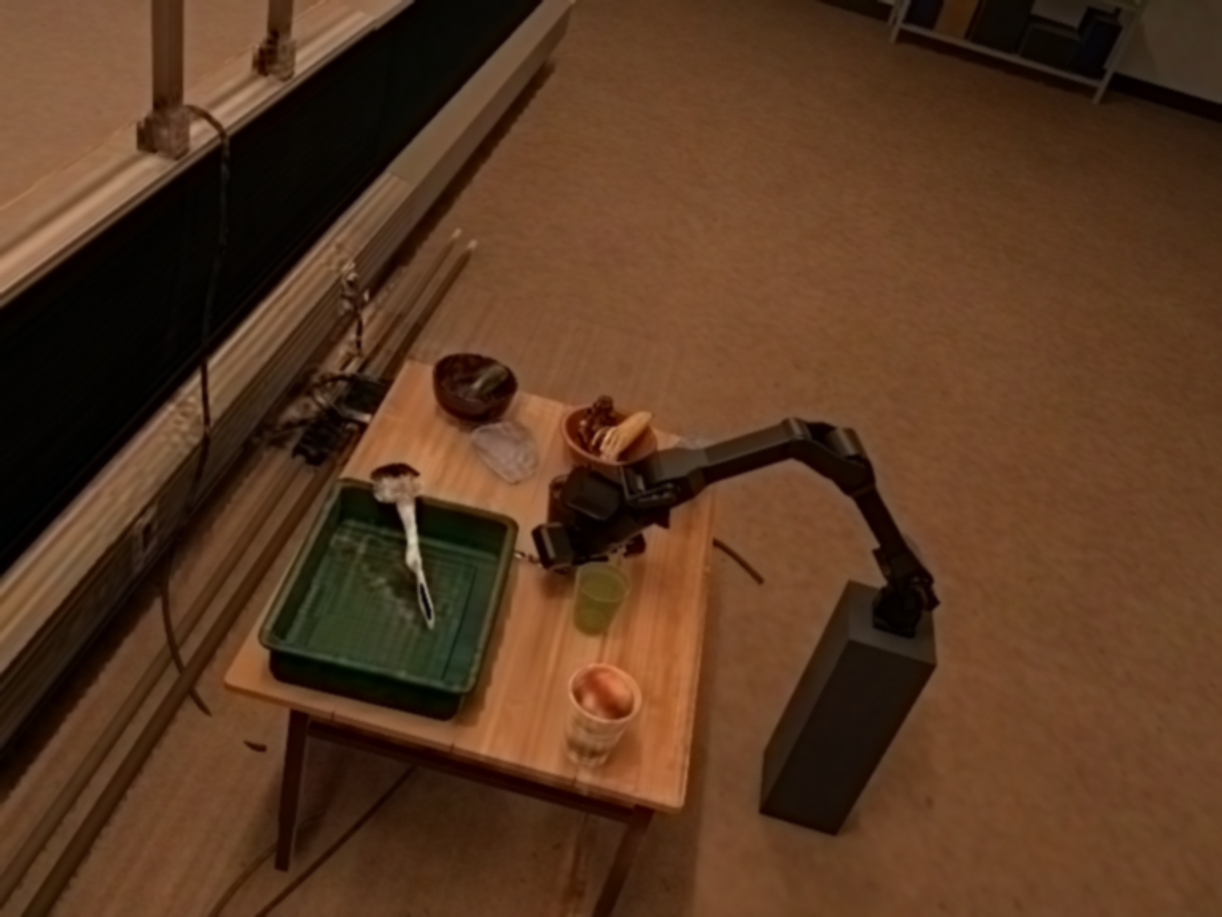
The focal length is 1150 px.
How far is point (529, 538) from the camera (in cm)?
174.7
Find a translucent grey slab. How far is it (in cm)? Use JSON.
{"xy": [502, 457], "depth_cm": 188.0}
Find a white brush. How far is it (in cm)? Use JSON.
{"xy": [393, 484], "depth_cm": 161.2}
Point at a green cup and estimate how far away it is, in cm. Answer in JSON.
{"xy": [600, 585], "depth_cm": 163.4}
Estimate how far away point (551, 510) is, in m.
1.697
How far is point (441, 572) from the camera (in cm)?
162.0
